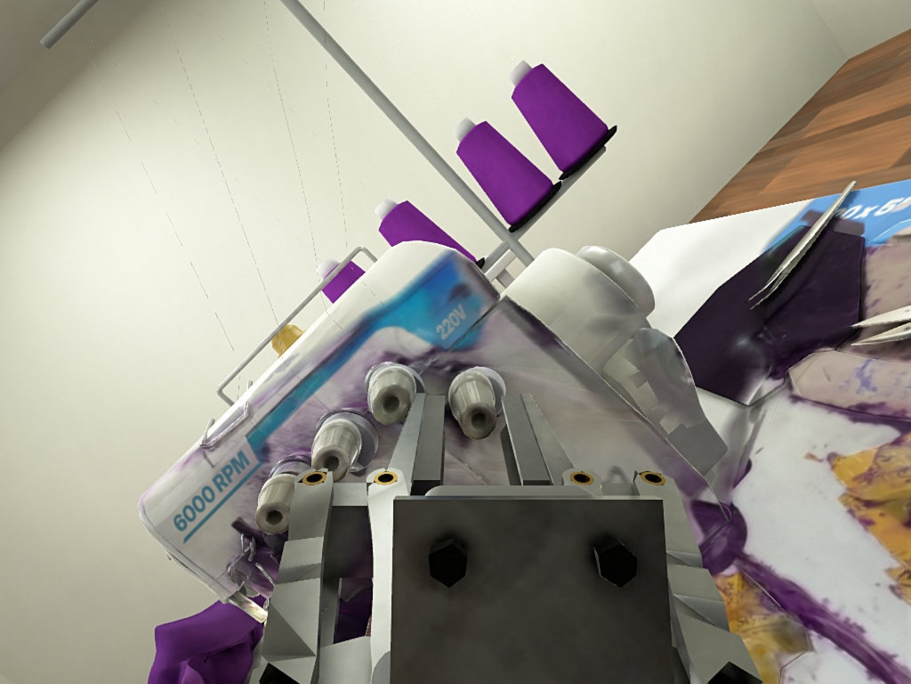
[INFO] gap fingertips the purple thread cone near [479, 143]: 40.0 cm.
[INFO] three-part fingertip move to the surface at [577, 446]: Right by 5.6 cm, down by 3.5 cm, forward by 3.9 cm.
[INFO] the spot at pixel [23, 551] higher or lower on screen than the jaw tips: Lower.
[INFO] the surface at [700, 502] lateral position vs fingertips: Right by 12.6 cm.
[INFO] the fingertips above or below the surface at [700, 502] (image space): Above.
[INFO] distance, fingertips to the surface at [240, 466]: 12.7 cm.
